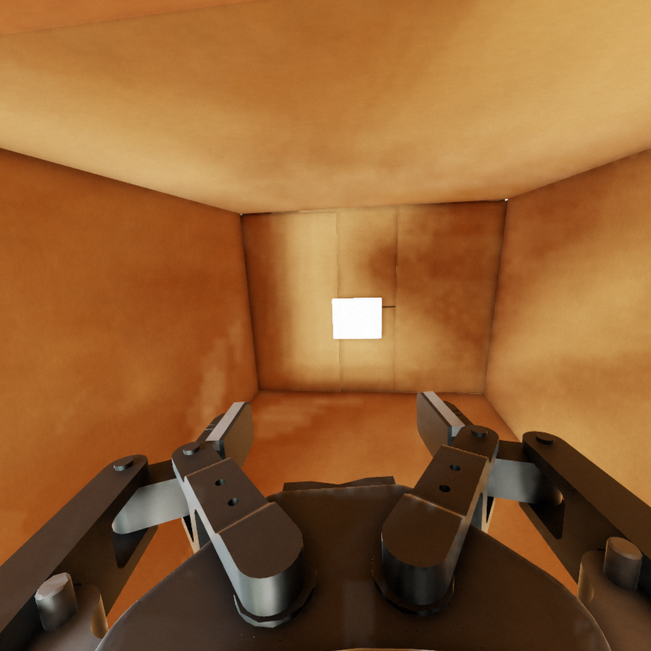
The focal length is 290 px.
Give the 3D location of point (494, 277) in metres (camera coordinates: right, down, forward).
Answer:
(0.219, -0.060, 0.372)

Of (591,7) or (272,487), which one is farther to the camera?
(272,487)

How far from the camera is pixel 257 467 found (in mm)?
296

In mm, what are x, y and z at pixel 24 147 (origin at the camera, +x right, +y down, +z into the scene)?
(-141, -83, 147)

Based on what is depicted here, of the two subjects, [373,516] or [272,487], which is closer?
[373,516]

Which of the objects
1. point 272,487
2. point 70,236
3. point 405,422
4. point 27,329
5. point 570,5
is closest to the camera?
point 570,5

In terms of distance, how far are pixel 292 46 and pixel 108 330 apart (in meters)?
0.198

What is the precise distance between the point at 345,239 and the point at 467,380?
0.855 ft

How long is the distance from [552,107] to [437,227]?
0.261m

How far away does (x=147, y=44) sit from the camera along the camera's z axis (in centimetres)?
7.8

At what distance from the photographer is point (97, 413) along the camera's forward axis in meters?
0.193

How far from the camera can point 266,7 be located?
0.067m

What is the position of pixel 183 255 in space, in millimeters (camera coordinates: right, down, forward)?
(-130, -63, 282)

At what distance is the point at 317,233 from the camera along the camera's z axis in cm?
39.2

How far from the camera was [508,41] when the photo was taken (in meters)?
0.078

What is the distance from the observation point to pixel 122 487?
83mm

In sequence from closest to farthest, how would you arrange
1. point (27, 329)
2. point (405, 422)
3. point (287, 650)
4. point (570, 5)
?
point (287, 650) → point (570, 5) → point (27, 329) → point (405, 422)

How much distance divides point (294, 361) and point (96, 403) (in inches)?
10.59

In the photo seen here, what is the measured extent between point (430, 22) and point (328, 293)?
340 mm

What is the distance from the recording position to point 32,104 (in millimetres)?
107

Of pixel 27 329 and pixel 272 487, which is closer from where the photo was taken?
pixel 27 329

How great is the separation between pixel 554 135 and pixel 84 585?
0.238 m

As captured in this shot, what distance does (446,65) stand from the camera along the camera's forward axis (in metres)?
0.087
